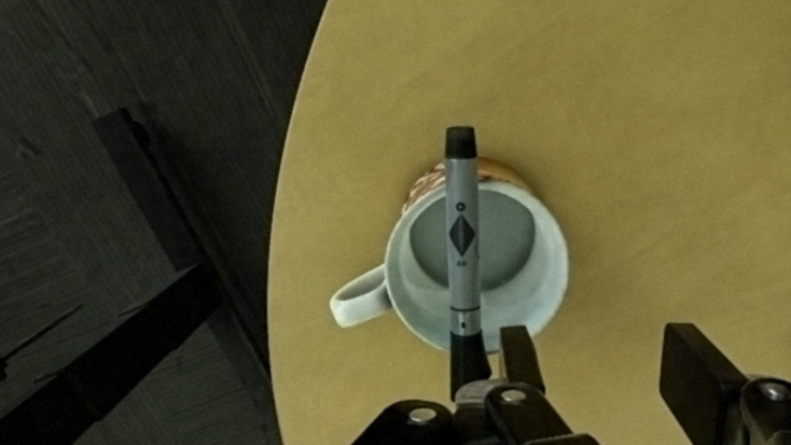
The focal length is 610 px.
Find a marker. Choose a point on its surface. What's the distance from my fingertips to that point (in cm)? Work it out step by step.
Where the fingertips would meet: at (592, 356), depth ≈ 16.7 cm
Marker: at (463, 302), depth ≈ 29.3 cm
Ahead = object depth − fingertip depth = 29.3 − 16.7 = 12.6 cm
Right of the fingertips ≈ -3.3 cm
Down from the fingertips ≈ -1.6 cm
Distance = √(ahead² + right² + down²) = √(12.6² + (-3.3)² + (-1.6)²) = 13.1 cm
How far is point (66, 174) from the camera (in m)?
1.09
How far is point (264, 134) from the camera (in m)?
1.07
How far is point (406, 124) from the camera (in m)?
0.37
